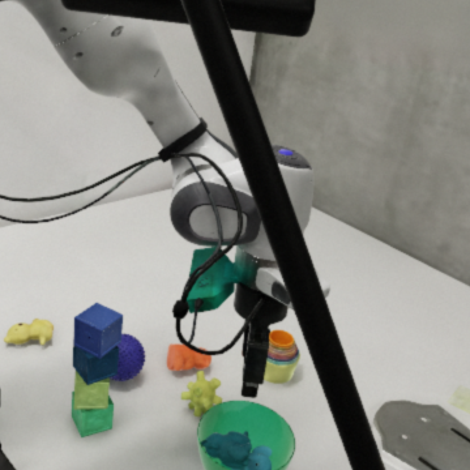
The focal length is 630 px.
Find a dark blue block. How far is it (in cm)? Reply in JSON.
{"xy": [82, 359], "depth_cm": 99.4}
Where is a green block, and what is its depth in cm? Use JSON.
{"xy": [93, 419], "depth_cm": 103.4}
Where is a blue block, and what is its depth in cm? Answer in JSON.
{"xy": [98, 333], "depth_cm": 95.8}
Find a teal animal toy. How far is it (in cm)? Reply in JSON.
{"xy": [229, 453], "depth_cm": 95.3}
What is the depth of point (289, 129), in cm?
202.7
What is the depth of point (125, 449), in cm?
102.6
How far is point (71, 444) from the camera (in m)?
1.022
